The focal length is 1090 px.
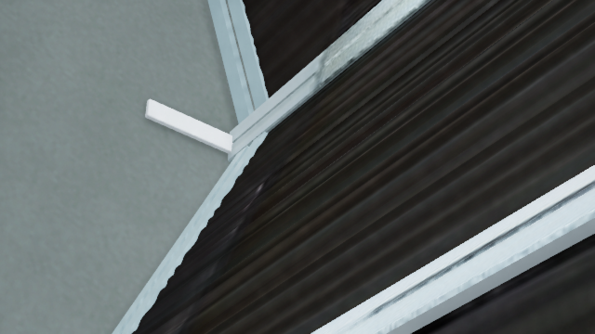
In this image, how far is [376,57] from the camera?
120.7cm

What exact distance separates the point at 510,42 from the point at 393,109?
0.537 ft

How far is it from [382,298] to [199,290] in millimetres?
465

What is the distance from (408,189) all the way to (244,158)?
64.7 centimetres

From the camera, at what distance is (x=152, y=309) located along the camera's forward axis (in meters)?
1.145

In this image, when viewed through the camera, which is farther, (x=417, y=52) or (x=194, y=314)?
(x=417, y=52)

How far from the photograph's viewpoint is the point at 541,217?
0.509 metres

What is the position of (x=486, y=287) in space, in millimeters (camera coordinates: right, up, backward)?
(86, -55, -498)

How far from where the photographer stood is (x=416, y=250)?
2.132ft

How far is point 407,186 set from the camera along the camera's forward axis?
30.08 inches

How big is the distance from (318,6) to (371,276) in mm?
758

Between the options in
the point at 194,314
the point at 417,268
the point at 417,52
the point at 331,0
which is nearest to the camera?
the point at 417,268

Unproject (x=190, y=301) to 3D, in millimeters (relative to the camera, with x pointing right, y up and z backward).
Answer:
(-102, -128, -1036)

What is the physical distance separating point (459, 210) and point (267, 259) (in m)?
0.314

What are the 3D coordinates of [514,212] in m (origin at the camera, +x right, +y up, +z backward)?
(0.109, -0.023, -0.552)

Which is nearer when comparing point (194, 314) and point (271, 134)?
point (194, 314)

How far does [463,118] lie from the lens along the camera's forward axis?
2.539 feet

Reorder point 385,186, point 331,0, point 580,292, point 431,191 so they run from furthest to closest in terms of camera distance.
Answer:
point 331,0
point 385,186
point 431,191
point 580,292

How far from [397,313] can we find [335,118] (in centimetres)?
60.5

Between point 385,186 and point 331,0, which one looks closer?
point 385,186

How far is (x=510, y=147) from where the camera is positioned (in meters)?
0.649

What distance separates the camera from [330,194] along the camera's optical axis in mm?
916

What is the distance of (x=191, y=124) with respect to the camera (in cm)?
144.9
